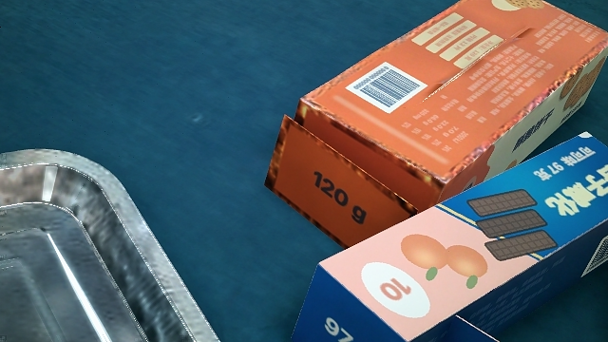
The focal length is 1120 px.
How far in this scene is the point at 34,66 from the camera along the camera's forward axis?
60.6 cm

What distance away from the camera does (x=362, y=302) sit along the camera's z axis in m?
0.46

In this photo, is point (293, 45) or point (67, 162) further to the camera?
point (293, 45)

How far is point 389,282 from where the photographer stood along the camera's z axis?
0.47m

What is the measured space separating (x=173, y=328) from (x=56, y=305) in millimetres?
52

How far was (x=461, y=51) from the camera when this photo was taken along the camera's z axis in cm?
62.9

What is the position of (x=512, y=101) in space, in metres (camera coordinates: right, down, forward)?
(0.112, -0.038, 0.602)

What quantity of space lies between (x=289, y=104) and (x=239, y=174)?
76mm

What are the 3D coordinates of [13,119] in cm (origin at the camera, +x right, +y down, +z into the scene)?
(-14.7, -2.6, 56.7)

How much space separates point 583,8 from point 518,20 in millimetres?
176

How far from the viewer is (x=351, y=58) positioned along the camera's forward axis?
2.280ft

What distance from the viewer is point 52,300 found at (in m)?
0.48

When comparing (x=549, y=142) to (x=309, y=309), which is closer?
(x=309, y=309)

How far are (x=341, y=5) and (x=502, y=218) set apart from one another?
0.27 metres

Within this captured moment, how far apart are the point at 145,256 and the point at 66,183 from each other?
61mm

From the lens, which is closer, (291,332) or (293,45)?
(291,332)

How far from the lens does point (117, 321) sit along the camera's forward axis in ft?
1.57

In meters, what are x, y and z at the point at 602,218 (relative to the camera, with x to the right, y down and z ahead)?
(0.145, 0.023, 0.546)

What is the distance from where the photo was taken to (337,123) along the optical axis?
1.808 ft

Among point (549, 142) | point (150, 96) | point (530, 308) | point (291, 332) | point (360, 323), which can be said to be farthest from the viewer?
point (549, 142)

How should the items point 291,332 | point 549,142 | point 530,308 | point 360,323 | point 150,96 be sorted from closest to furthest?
point 360,323 < point 291,332 < point 530,308 < point 150,96 < point 549,142

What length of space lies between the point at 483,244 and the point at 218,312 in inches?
4.84

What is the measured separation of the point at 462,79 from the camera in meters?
0.61
